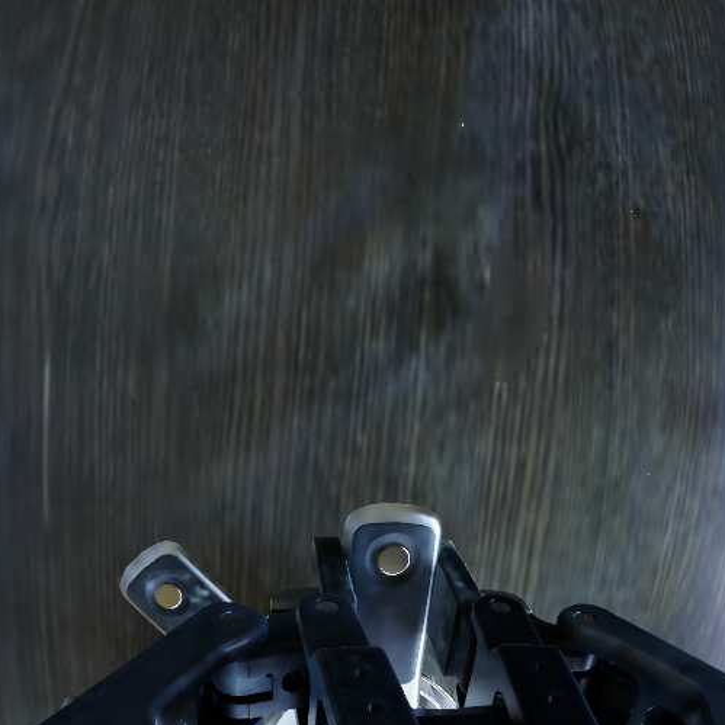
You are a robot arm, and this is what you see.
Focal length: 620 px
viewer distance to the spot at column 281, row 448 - 0.23 meters
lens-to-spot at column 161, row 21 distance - 0.23 meters
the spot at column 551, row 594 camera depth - 0.23 meters
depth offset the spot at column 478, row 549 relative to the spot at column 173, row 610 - 0.06 meters
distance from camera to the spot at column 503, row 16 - 0.24 meters
